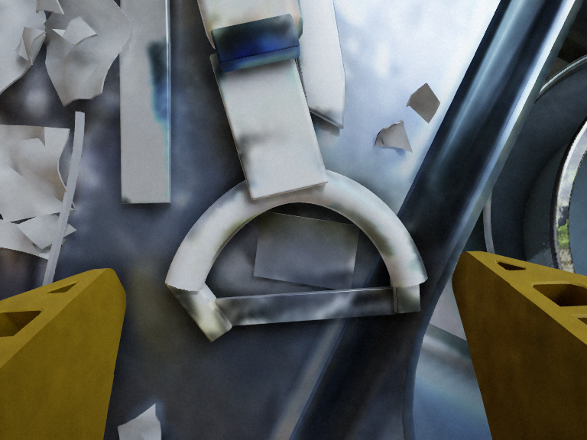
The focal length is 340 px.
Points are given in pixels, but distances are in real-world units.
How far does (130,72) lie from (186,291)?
0.062m

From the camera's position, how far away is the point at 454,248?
0.336 ft

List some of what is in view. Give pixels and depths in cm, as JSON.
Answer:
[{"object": "white vegetable peeler", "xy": [293, 247], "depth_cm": 10.0}, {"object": "silver metal bowl", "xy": [550, 220], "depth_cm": 18.3}]

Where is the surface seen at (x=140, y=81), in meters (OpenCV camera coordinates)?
(-0.042, -0.038, 0.094)

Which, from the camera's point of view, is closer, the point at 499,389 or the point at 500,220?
the point at 499,389

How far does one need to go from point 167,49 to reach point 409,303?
3.84 inches

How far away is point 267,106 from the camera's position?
84 mm

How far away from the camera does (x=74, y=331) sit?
2.97 inches

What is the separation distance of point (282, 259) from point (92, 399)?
0.189 ft

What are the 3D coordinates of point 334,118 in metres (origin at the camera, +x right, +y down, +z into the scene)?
(0.012, -0.029, 0.097)

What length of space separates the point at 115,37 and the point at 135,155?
0.032m

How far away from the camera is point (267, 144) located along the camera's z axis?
8.4 cm

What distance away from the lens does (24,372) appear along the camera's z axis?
2.38 inches

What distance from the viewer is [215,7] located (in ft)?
0.257

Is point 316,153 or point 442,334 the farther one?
point 442,334

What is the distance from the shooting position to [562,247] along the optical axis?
18.1 centimetres

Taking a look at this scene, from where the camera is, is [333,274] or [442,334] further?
[442,334]

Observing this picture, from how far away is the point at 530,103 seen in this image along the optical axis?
0.339ft
